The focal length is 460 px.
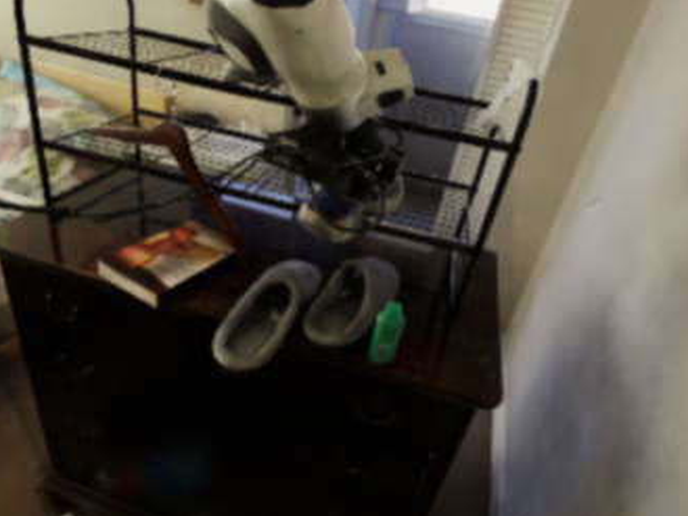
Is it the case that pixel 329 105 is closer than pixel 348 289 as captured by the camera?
Yes

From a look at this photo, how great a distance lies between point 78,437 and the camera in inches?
40.15

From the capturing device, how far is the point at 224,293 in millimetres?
773

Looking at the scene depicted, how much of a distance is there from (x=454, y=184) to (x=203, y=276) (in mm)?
546

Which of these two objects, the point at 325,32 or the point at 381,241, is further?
the point at 381,241

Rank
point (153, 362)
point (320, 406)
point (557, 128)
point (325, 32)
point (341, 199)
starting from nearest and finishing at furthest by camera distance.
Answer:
point (325, 32), point (341, 199), point (320, 406), point (153, 362), point (557, 128)

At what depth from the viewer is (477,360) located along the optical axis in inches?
28.80

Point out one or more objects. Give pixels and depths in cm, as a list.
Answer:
- black metal shoe rack (21, 38): 73.1 cm
- book (143, 270): 74.6 cm
- wooden clothes hanger (164, 130): 76.7 cm

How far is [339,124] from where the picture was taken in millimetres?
512

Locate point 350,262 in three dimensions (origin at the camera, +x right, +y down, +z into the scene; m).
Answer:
(0.010, 0.007, 0.754)

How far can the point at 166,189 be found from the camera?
3.498 ft

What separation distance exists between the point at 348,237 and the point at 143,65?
416 millimetres

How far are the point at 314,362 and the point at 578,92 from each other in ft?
4.28

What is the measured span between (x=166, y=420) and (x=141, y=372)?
11.4cm

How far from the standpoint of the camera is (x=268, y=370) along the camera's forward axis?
76.4 cm

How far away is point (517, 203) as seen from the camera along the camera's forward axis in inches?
67.05

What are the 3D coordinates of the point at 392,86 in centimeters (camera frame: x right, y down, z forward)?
(5.3, -18.7, 49.7)

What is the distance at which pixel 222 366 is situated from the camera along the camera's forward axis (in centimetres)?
62.6
